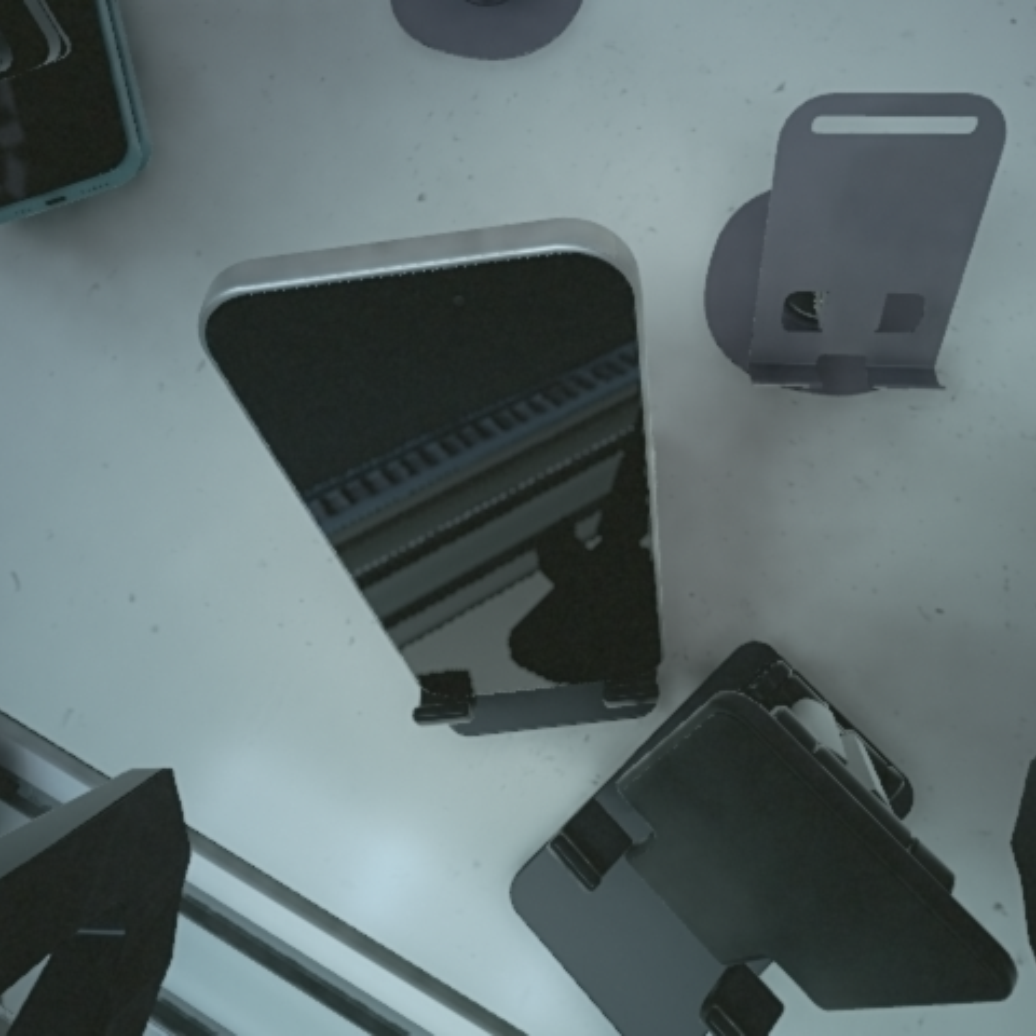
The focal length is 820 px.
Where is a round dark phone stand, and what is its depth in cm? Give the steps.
Position in the image: (873, 264)
Endpoints: (810, 392), (884, 93)
Apparent size = √((884 - 810)² + (392 - 93)²) = 308 px
True size ≈ 8.2 cm
Distance = focal length · true size / apparent size = 820 · 8.2 / 308 = 21.8 cm
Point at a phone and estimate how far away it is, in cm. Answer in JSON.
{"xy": [139, 117], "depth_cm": 33.0}
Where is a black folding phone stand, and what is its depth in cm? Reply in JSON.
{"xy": [778, 793], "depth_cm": 15.0}
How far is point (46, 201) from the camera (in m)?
0.317
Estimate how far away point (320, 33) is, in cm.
34.3
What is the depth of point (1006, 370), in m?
0.286
